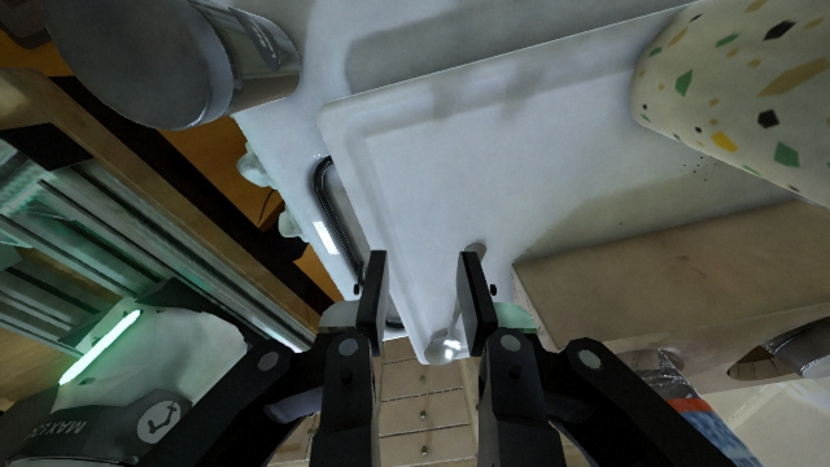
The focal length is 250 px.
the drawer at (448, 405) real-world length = 0.5 m
